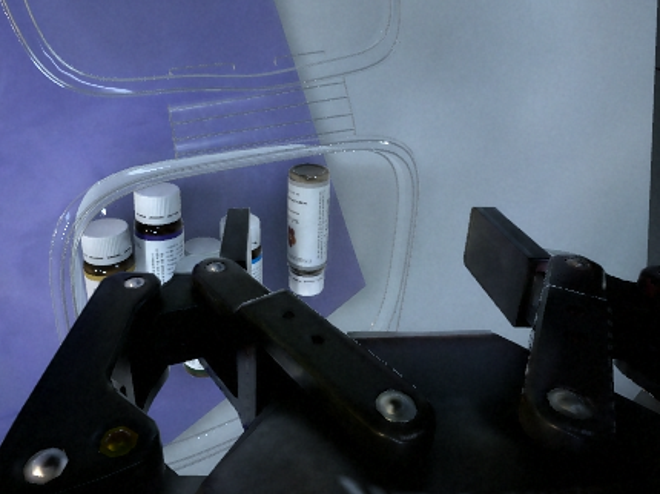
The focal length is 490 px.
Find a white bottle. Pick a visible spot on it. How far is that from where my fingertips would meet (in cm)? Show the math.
Where the fingertips would meet: at (354, 222), depth: about 17.2 cm
White bottle: at (315, 189), depth: about 26.9 cm
Ahead = object depth - fingertip depth = 26.9 - 17.2 = 9.7 cm
Right of the fingertips: about -0.4 cm
Down from the fingertips: about -1.4 cm
Straight-line distance = sqrt(ahead^2 + right^2 + down^2) = sqrt(9.7^2 + (-0.4)^2 + (-1.4)^2) = 9.8 cm
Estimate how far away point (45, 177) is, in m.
0.22
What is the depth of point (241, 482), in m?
0.07
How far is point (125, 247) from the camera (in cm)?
22.4
